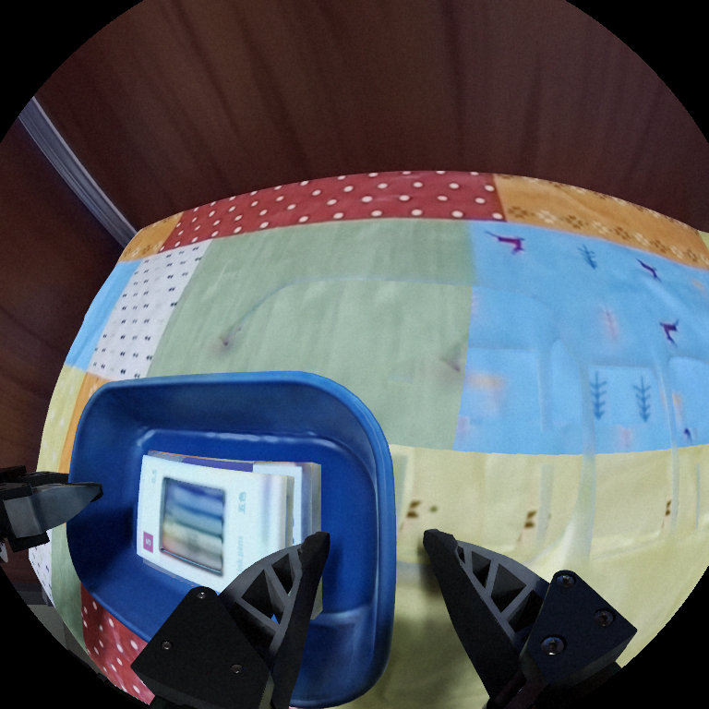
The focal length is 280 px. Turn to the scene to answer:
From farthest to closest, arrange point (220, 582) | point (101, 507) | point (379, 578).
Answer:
point (101, 507), point (220, 582), point (379, 578)

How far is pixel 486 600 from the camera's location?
48mm

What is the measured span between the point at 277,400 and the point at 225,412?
4.5 centimetres

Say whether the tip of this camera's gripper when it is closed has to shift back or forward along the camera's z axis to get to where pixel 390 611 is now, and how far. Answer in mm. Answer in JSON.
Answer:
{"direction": "back", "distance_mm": 28}

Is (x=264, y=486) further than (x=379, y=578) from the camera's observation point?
Yes

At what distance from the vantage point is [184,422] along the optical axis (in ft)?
0.584

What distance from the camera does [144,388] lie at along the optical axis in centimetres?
14.6

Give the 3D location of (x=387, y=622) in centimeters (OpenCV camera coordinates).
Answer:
(1.2, 9.6, 6.9)

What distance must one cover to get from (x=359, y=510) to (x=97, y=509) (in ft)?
0.711

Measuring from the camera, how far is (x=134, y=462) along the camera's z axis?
0.611 feet

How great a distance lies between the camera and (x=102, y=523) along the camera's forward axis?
137mm

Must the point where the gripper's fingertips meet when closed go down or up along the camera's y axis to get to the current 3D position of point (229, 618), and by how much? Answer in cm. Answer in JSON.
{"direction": "up", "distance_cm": 2.8}

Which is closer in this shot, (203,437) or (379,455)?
(379,455)

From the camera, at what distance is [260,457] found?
170mm

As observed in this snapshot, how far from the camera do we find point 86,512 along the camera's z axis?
0.128 meters

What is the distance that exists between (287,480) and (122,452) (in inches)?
6.84

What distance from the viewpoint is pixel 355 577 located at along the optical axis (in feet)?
0.412

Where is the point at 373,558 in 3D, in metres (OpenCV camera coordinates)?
(0.010, 0.112, 0.128)

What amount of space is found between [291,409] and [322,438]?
0.112ft

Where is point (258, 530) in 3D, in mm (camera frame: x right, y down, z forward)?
(-50, 92, 124)

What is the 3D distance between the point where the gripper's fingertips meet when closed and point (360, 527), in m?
0.042

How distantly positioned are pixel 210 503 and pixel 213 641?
126 millimetres

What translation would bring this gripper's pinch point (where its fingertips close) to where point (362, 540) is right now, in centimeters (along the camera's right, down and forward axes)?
(-0.3, 2.0, 3.6)

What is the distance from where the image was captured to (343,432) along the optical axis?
0.464 ft

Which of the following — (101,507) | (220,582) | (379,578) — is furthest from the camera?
(101,507)

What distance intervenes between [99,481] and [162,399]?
0.375ft
